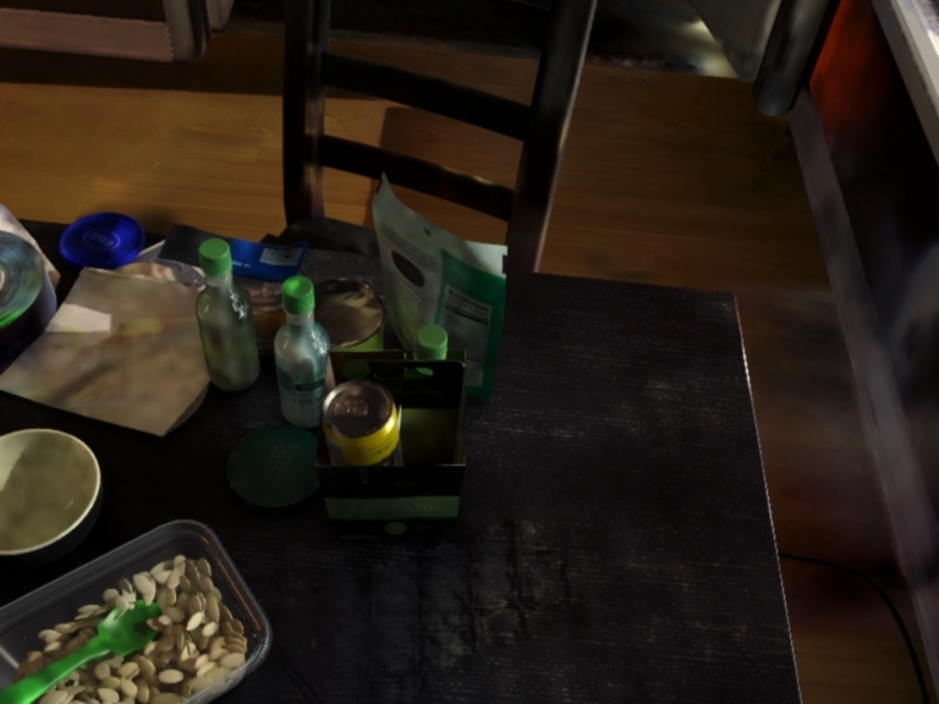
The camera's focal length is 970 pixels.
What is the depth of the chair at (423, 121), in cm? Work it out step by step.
Physical span ≈ 41.3 cm
Edge pixels: (282, 107), (567, 136)
Span in the image = √((567 − 282)² + (136 − 107)²) = 286 px
Distance from the camera = focal length × physical span ÷ span in the image = 970 × 41.3 ÷ 286 = 140.1 cm
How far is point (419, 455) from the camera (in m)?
0.829
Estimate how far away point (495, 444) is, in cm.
89.3
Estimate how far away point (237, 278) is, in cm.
92.5
